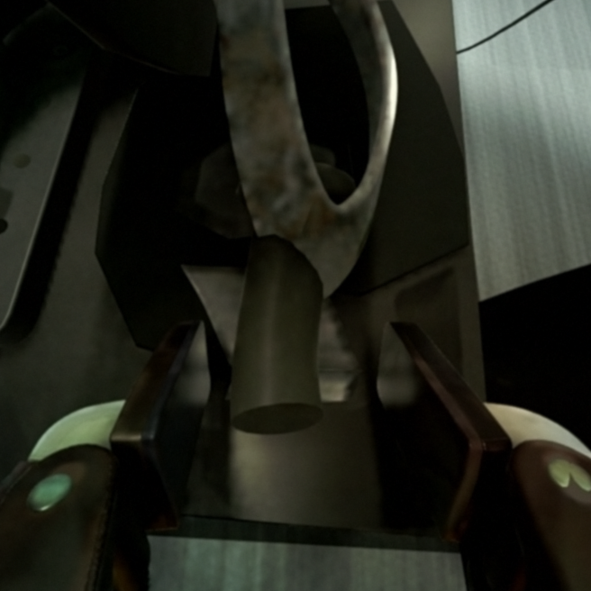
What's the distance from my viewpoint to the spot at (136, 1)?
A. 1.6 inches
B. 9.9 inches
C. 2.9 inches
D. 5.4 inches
C
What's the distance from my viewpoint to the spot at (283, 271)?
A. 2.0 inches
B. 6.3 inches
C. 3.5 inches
C
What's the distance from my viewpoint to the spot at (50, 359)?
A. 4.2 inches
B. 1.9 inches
A
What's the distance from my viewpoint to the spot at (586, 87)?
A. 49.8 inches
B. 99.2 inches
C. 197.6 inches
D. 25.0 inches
A
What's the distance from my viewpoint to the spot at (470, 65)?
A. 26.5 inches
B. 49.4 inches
B
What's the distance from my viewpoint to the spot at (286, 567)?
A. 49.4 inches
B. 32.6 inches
B
